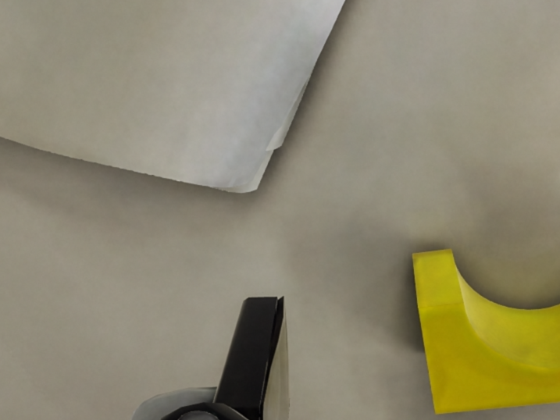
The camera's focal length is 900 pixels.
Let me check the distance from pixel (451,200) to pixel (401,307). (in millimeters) 32 millimeters
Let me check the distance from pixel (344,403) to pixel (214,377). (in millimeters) 36 millimeters
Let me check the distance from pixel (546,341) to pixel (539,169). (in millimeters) 42 millimeters
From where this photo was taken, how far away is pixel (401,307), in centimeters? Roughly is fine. 24 centimeters
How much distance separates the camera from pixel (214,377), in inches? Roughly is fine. 10 inches
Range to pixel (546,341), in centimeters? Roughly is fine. 21 centimeters
